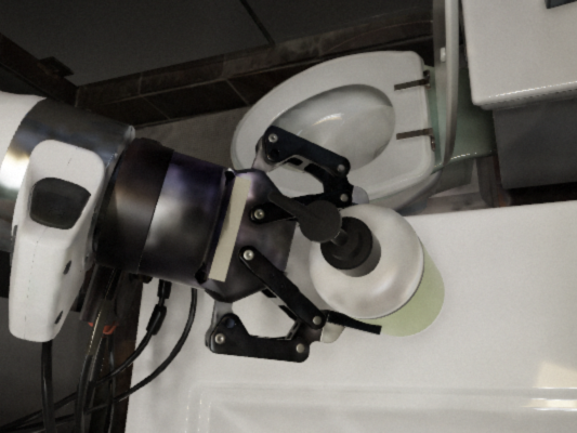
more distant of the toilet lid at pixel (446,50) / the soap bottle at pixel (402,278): The toilet lid.
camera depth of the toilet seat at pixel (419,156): 0.97 m.
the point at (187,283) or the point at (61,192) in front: The point at (61,192).
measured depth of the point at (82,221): 0.23 m.
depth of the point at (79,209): 0.23 m.
